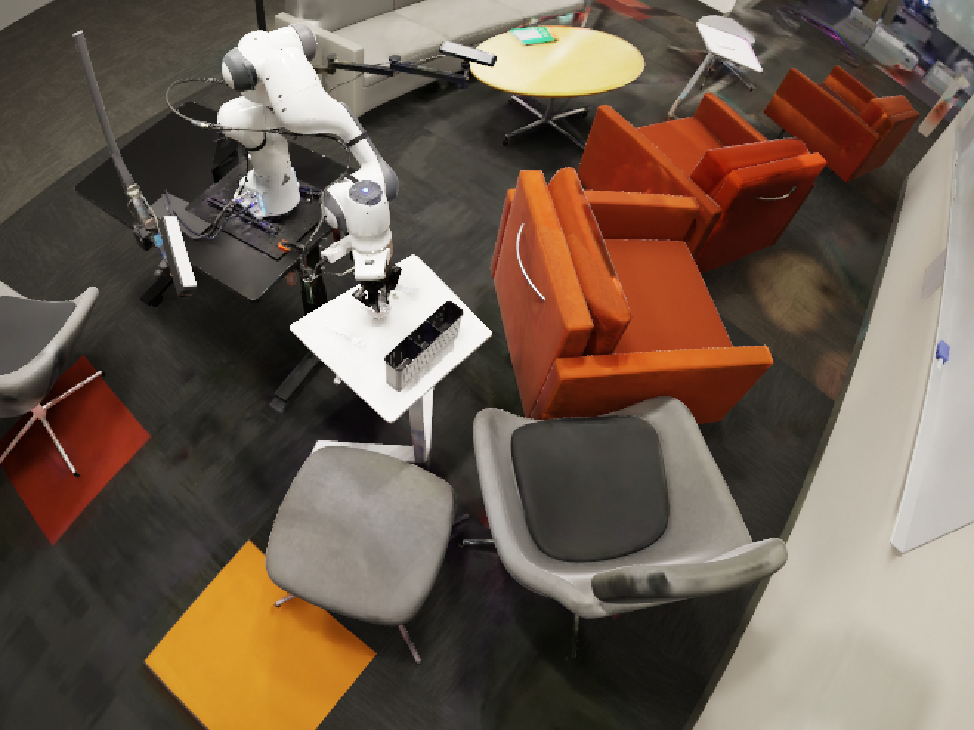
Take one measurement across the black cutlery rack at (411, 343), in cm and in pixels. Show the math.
True size ≈ 27.9 cm
Opposite edges: (385, 378), (460, 307)
Apparent size = √((460 - 385)² + (378 - 307)²) = 103 px
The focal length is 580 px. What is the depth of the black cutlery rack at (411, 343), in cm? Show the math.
Distance from the camera = focal length × true size / apparent size = 580 × 27.9 / 103 = 157.1 cm
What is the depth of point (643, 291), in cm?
218.0
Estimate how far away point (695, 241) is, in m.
2.389
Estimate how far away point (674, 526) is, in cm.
178.2
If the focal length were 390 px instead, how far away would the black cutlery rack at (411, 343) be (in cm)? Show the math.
Distance from the camera = focal length × true size / apparent size = 390 × 27.9 / 103 = 105.6 cm
